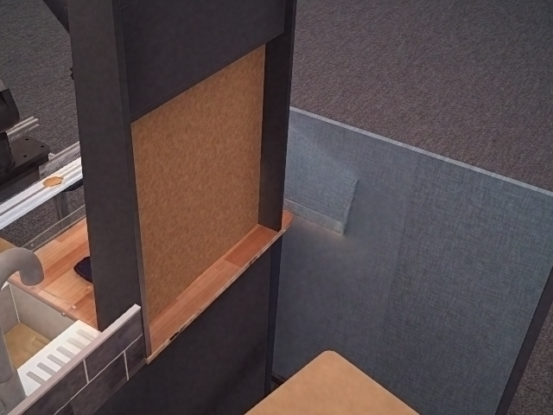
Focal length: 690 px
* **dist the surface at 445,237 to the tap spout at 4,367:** 71.4 cm.
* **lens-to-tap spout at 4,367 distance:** 78.9 cm.
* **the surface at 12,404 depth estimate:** 81.8 cm.
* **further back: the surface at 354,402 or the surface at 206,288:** The surface at 206,288.
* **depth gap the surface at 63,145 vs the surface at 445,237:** 113.2 cm.
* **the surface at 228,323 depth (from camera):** 114.3 cm.
